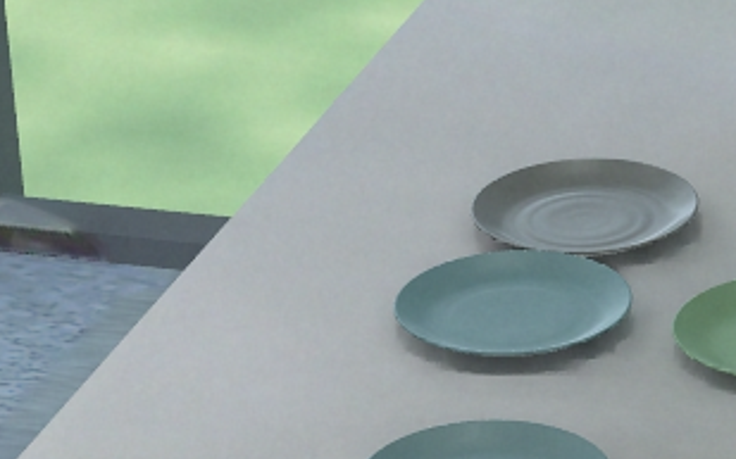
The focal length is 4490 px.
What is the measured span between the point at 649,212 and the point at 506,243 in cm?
13.7

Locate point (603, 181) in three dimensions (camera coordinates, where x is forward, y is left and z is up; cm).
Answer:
(365.7, -19.2, 3.9)

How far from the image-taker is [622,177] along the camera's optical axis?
3.66m

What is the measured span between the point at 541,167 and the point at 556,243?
0.12 m

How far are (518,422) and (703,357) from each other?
0.17 metres

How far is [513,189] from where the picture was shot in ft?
11.96

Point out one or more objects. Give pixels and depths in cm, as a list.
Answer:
- teal plate (551, 305): 345.6 cm

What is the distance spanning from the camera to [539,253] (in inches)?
138.38

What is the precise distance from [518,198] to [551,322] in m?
0.23

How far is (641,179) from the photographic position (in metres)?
3.65

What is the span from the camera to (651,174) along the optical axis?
11.965ft

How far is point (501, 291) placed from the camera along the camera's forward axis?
348.5 centimetres

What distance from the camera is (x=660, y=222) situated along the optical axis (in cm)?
358.3

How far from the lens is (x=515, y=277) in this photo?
11.495 ft

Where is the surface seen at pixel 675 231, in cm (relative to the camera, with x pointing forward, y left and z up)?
(353.6, -24.2, -0.2)
